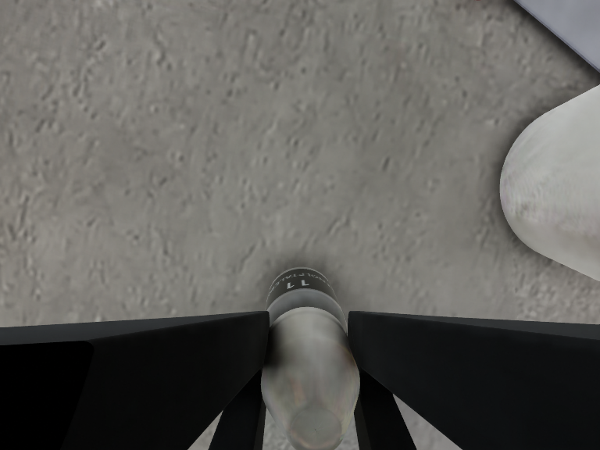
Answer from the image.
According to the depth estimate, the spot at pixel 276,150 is 0.106m from the camera.
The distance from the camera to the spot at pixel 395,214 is 0.108m.
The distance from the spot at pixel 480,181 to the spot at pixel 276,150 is 0.070m.
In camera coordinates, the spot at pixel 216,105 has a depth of 0.105m.
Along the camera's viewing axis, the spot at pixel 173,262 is 0.111m out.
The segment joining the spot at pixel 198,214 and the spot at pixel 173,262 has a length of 0.020m.
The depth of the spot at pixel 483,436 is 0.022m.
